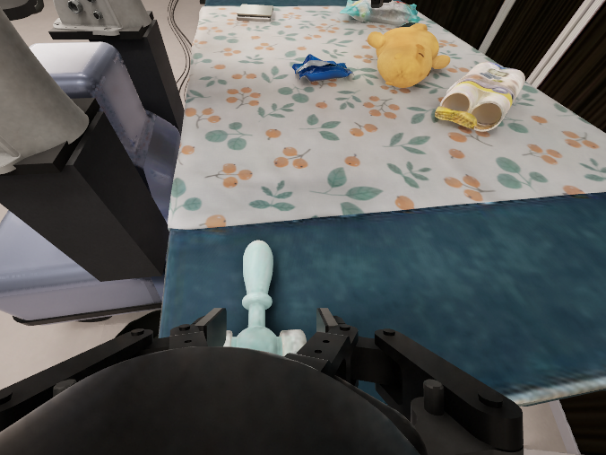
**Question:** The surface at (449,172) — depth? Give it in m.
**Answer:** about 0.362 meters

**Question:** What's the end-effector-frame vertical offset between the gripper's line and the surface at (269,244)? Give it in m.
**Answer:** 0.048 meters up

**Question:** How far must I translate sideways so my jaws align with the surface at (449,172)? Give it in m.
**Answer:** 0.238 meters to the right

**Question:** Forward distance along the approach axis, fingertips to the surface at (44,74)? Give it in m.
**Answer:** about 0.164 meters

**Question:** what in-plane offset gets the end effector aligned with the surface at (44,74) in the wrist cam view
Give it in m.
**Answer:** 0.307 meters to the left and 0.269 meters up

